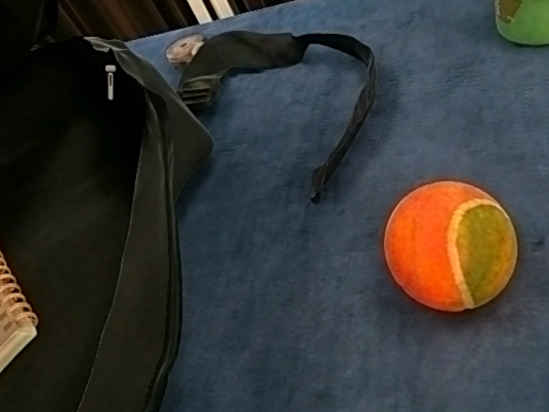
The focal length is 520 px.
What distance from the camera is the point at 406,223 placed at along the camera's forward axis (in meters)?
0.180

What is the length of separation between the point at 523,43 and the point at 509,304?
168 mm

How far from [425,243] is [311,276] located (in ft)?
0.239

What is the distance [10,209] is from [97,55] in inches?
5.28

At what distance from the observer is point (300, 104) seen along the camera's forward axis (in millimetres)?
328

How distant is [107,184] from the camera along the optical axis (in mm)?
330

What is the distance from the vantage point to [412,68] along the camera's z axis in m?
0.309

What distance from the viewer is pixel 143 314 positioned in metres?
0.190

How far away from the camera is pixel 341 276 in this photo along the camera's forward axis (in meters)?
0.228

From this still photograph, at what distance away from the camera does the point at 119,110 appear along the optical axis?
0.406 m

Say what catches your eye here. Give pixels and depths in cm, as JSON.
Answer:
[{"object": "green patterned container", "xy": [523, 22], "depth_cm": 27.2}]

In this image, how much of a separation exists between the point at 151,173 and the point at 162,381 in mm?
101

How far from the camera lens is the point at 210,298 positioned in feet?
0.817

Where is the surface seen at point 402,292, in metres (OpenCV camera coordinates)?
(0.053, 0.034, 0.212)

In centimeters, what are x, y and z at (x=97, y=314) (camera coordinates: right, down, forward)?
(-7.5, 4.5, 23.4)
